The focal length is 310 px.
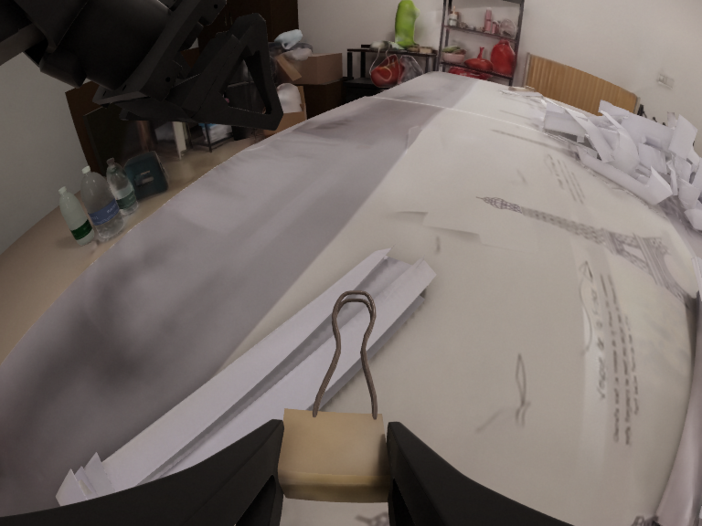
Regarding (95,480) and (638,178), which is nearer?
(95,480)

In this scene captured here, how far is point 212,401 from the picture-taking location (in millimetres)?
128

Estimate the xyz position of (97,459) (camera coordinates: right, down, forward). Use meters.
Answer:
(-0.127, 0.099, 0.092)

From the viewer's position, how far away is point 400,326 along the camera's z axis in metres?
0.182

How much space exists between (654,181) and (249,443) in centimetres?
59.2

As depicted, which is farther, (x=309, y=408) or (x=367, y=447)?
(x=309, y=408)

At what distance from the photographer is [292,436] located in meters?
0.066

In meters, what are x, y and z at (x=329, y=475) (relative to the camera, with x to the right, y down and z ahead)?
(-0.005, 0.048, 0.058)

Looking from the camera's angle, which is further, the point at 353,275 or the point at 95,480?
the point at 353,275

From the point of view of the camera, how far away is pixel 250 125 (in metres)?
0.163

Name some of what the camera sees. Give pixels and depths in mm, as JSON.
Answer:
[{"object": "large water bottle", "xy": [103, 215], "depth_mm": 1383}, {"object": "gold binder clip", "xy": [354, 461], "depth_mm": 61}]

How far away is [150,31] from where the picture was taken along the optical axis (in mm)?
95

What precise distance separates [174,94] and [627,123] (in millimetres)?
747

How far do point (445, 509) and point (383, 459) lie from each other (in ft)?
0.127

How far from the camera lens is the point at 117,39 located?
0.084m

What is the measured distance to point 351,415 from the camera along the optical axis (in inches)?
2.90

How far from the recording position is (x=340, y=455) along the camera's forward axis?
0.206 feet

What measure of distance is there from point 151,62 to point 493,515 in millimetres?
176
